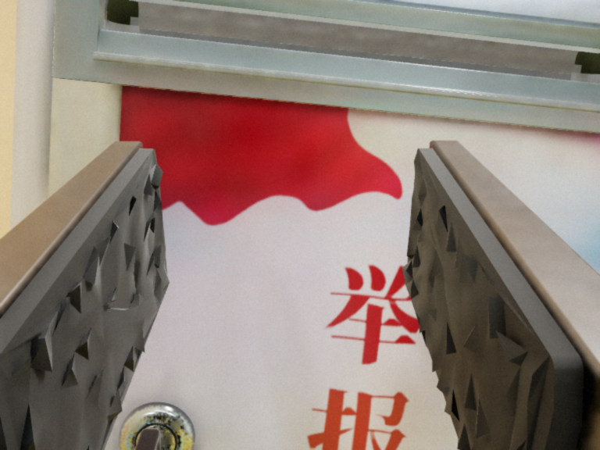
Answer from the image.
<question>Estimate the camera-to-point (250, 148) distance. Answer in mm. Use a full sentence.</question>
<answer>Point (250, 148) appears at a camera distance of 169 millimeters.</answer>
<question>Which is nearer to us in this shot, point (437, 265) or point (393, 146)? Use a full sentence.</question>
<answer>In the comparison between point (437, 265) and point (393, 146), the closer to the camera is point (437, 265).</answer>
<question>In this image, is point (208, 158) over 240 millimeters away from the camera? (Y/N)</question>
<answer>N</answer>
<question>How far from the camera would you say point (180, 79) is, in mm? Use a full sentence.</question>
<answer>Measured from the camera, point (180, 79) is 162 millimeters away.</answer>
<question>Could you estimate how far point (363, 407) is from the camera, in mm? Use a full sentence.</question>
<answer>Looking through the camera, point (363, 407) is about 183 millimeters away.</answer>
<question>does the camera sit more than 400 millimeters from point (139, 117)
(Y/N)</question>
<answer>N</answer>
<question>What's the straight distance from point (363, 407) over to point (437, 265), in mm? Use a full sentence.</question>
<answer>The 3D distance between point (363, 407) and point (437, 265) comes to 120 millimeters.</answer>
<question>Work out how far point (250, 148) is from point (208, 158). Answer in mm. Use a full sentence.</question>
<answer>Point (208, 158) lies at a distance from point (250, 148) of about 12 millimeters.</answer>
